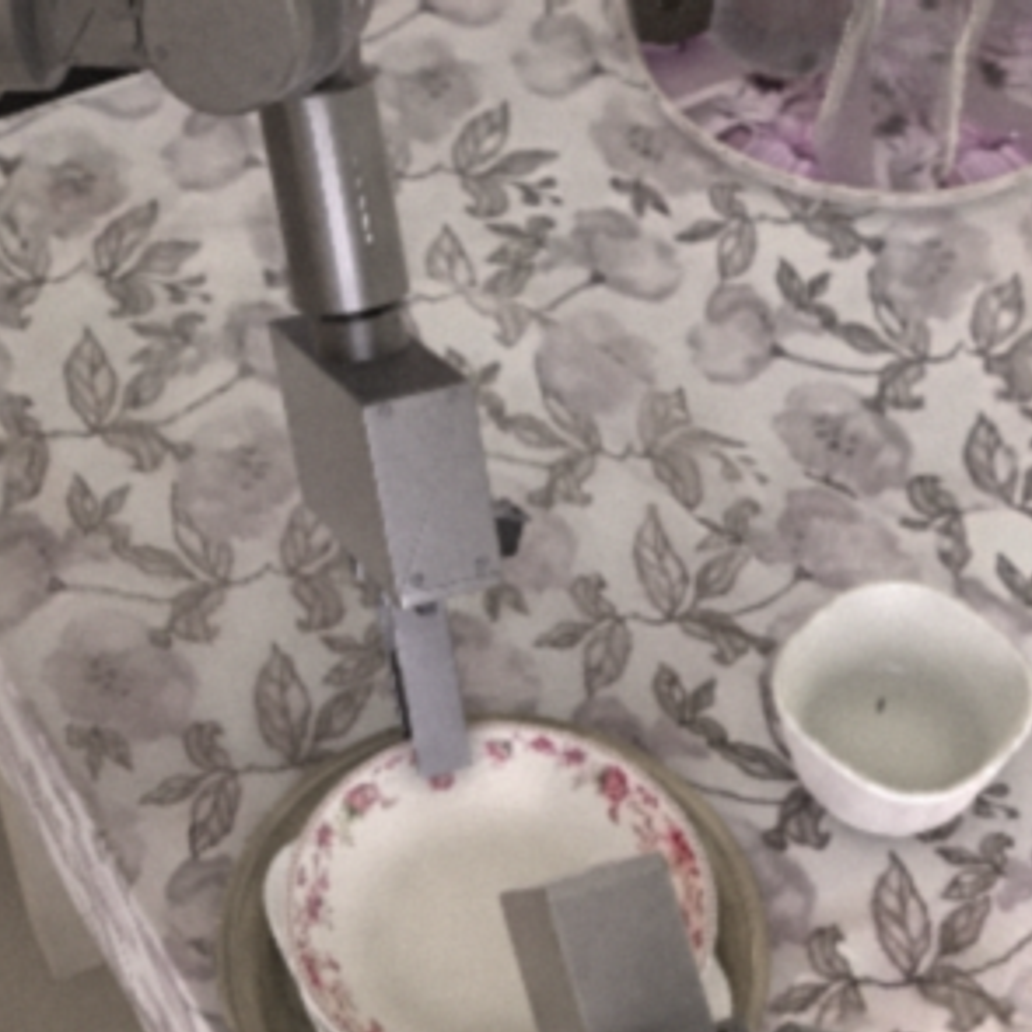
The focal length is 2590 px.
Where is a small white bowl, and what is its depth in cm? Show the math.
Position in the image: (879, 701)
Edge pixels: (808, 790), (982, 616)
Apparent size = √((982 - 808)² + (790 - 616)²) = 246 px
Physical size ≈ 11.3 cm
Distance from the camera = focal length × physical size / apparent size = 2590 × 11.3 / 246 = 119.0 cm
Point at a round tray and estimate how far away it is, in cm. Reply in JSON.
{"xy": [785, 110], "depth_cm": 142.3}
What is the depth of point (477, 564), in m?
1.009
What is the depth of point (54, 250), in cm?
134.3
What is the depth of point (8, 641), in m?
1.214
